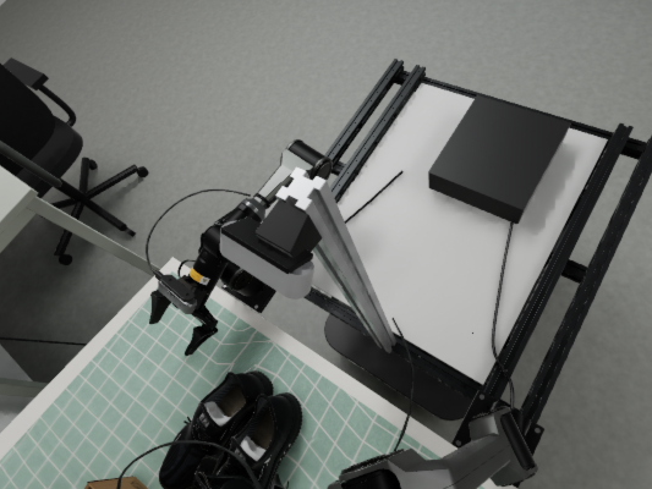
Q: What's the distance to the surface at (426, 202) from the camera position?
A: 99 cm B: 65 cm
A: A
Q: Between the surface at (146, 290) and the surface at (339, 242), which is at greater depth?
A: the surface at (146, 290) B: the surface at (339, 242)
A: A
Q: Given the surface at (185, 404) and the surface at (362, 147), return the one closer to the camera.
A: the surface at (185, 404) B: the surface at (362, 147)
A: A
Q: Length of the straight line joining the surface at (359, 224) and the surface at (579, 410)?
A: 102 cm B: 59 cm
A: A
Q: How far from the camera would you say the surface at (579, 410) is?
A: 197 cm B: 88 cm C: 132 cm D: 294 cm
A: C
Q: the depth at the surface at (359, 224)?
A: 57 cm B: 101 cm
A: B
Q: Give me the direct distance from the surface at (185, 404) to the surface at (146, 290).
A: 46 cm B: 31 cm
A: B
